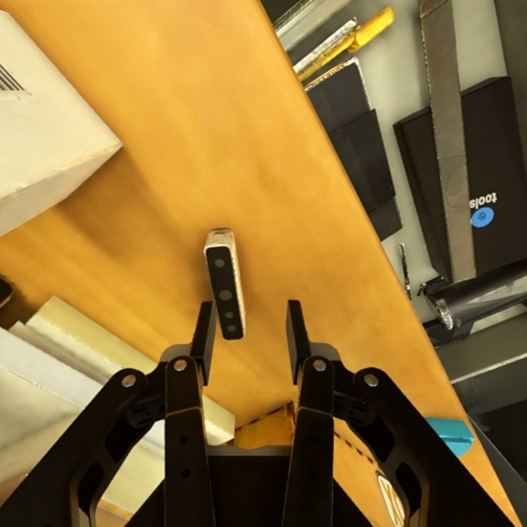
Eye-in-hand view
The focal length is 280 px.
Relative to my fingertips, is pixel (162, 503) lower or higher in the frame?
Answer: Pixel (162, 503) is lower in the frame.
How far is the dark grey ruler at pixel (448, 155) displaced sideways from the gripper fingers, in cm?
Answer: 20.2 cm to the right.
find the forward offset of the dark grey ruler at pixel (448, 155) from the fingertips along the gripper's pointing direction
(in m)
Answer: Roughly 0.187 m.
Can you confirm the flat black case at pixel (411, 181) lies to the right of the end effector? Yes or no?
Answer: Yes.
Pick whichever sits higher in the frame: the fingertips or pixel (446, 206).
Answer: In the frame, pixel (446, 206) appears higher than the fingertips.
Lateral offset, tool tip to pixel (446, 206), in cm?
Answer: For pixel (446, 206): 21.6 cm to the right.
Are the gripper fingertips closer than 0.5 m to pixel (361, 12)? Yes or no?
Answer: Yes.
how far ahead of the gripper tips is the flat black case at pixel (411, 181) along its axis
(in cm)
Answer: I'd say 20.4 cm.
